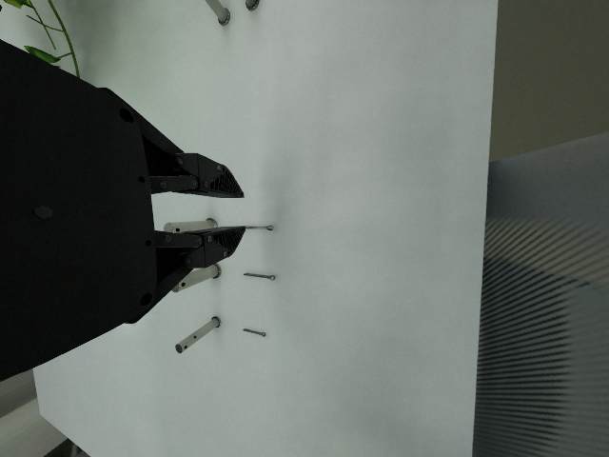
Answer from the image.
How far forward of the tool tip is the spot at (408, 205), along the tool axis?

About 1.1 cm.

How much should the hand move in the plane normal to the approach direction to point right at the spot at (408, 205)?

18.6 cm right and 1.3 cm up.

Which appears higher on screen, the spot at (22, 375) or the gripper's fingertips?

The gripper's fingertips.

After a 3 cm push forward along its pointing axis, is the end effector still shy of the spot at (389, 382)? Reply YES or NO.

NO.

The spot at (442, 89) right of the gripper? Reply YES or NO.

YES.

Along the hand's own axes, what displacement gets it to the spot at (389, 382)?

17.7 cm right, 19.5 cm down and 1.3 cm forward.

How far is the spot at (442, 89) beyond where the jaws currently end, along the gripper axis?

About 0.6 cm.

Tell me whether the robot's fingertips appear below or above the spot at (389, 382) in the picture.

Above.

